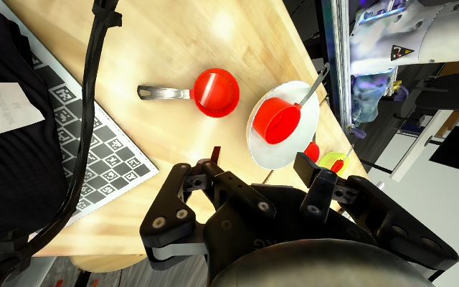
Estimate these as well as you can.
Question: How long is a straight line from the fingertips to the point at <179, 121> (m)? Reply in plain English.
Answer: That's about 0.15 m.

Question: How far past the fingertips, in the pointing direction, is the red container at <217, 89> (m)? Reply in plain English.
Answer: Roughly 0.10 m.

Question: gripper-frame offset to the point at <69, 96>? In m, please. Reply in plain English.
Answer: Go 0.23 m left, 0.06 m up and 0.02 m forward.

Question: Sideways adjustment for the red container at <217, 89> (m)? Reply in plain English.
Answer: Approximately 0.06 m left.

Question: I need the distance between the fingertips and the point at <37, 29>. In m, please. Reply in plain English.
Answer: Looks like 0.27 m.

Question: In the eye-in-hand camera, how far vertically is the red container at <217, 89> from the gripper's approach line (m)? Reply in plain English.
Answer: Looks like 0.07 m up.

